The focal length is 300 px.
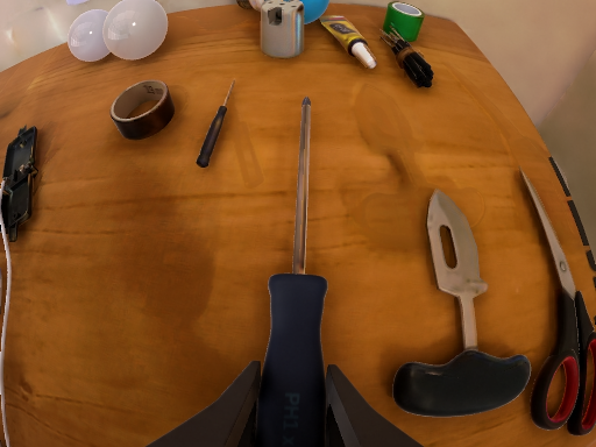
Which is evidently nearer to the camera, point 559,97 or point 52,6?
point 52,6

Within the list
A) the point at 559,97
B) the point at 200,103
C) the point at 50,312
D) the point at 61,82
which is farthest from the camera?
the point at 559,97

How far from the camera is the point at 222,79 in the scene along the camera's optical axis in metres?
0.195

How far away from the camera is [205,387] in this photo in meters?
0.111

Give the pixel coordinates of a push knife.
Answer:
[487,381]

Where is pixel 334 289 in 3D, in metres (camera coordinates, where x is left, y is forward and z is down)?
(-0.017, 0.133, 0.030)

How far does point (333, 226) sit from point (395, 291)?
44 mm

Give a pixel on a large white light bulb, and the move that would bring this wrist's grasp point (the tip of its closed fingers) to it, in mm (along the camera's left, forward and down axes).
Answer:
[134,27], offset (125, 71, -208)

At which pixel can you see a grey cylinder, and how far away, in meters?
[275, 28], 0.183 meters

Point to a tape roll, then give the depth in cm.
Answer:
(149, 89), 17.6 cm

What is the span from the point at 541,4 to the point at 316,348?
47.9 cm

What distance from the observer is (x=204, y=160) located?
154 millimetres

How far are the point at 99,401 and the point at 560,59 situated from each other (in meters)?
0.657

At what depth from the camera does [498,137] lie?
0.606ft

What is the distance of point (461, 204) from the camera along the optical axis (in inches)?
6.15

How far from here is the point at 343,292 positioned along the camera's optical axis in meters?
0.133

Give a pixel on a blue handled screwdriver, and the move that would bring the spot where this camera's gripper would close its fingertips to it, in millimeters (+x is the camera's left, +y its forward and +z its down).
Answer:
[298,292], offset (-2, 2, -32)

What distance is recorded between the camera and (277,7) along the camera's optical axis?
0.175m

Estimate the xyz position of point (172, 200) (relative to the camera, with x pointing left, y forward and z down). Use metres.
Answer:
(0.068, 0.150, -0.012)

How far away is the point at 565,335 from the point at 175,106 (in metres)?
0.288

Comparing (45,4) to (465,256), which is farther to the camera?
(45,4)

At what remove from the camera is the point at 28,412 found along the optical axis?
9.1 centimetres
